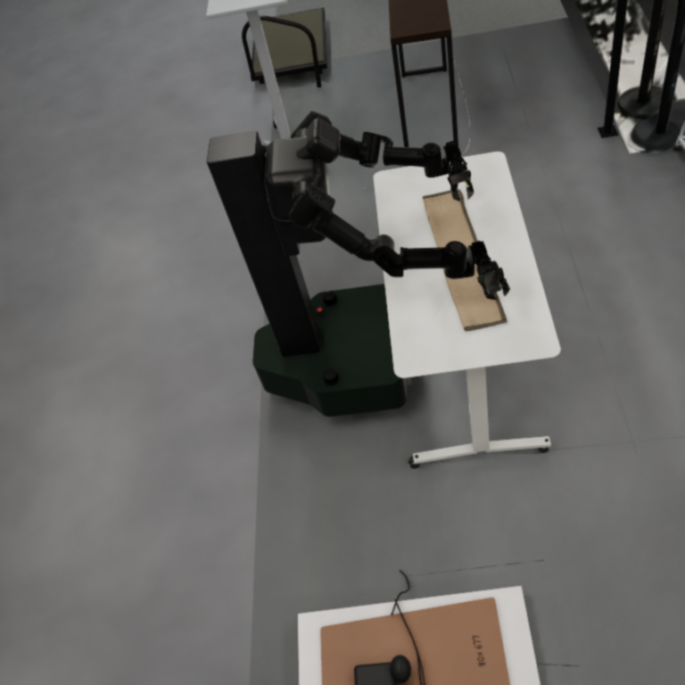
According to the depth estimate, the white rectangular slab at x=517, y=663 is 9 feet from the camera.
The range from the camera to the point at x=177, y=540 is 11 feet.
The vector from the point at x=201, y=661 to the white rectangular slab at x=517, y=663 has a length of 4 feet.
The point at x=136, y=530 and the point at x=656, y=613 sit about 7 feet from each other.
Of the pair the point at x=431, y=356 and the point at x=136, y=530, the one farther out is the point at x=136, y=530.
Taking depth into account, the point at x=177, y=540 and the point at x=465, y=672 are 5 feet apart.
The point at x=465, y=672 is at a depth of 9 feet.
